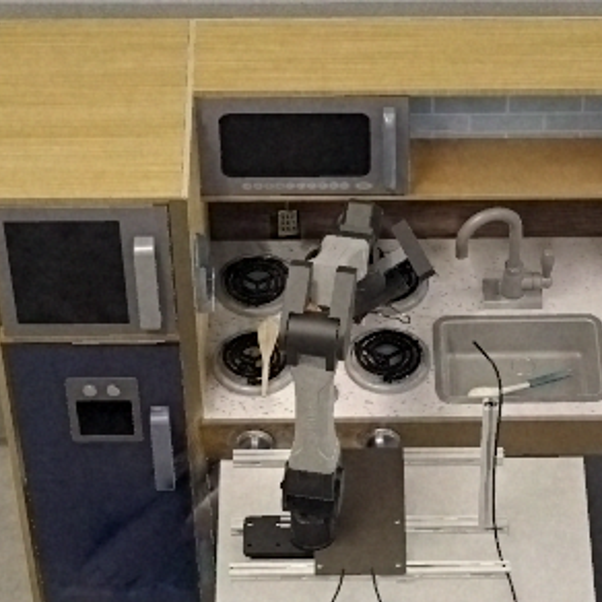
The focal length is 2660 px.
The overall length of the microwave door at 318,130 works out to 0.31 m.
The dark blue fridge door at 110,438 and the microwave door at 318,130 sit about 0.57 m from each other.
